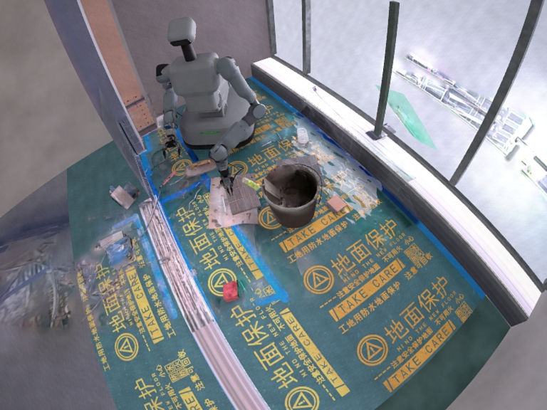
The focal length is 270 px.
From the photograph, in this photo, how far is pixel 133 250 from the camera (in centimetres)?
160.3

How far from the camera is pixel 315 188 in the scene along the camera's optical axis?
1.618 m

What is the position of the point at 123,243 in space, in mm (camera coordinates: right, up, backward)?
(-958, -243, -1564)

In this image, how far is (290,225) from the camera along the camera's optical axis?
5.374ft

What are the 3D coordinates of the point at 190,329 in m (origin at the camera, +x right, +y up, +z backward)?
(-0.449, -0.672, -1.335)

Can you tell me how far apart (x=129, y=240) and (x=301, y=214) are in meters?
1.101

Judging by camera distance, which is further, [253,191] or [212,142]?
[212,142]

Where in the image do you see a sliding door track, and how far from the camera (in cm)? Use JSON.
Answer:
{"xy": [227, 377], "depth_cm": 118.1}

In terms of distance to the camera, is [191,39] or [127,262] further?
[127,262]

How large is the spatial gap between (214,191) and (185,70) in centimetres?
83.3

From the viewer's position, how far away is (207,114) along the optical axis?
190.2 centimetres

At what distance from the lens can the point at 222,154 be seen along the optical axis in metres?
1.578

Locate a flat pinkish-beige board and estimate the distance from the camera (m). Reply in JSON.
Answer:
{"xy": [218, 221], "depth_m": 1.726}

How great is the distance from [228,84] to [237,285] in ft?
4.986

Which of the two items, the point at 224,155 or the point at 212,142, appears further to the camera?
the point at 212,142

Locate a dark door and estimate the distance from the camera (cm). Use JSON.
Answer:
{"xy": [107, 123], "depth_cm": 138.4}

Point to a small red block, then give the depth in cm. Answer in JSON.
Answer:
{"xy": [228, 290], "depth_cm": 139.8}

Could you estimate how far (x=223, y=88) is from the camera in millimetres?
1889

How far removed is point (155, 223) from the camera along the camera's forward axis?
5.712 feet

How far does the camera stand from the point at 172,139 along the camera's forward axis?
174.0 centimetres

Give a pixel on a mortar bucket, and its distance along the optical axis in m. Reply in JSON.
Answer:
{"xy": [287, 179], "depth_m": 1.702}

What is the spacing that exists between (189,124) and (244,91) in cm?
59.2
